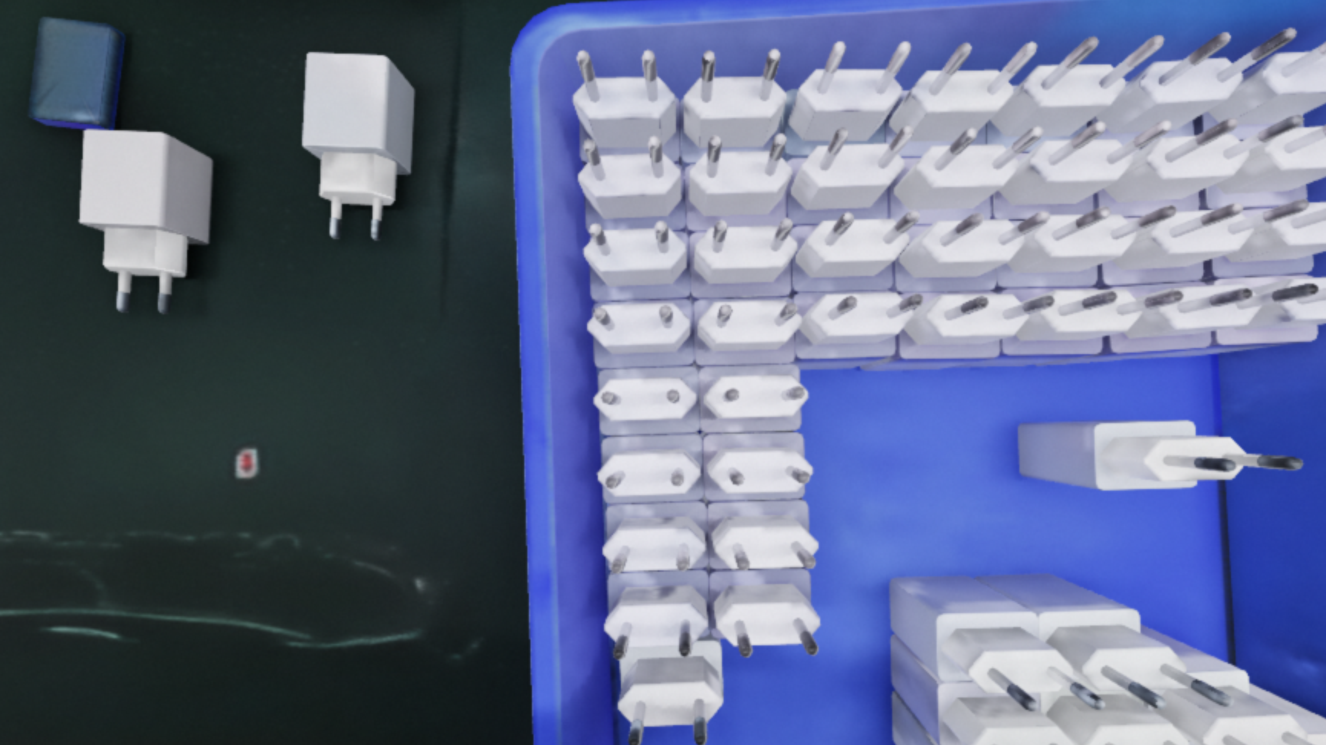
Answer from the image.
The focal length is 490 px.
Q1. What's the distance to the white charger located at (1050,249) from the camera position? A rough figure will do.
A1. 6 inches.

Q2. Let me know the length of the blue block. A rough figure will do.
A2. 2 inches.

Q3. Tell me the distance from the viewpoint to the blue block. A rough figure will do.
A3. 9 inches.

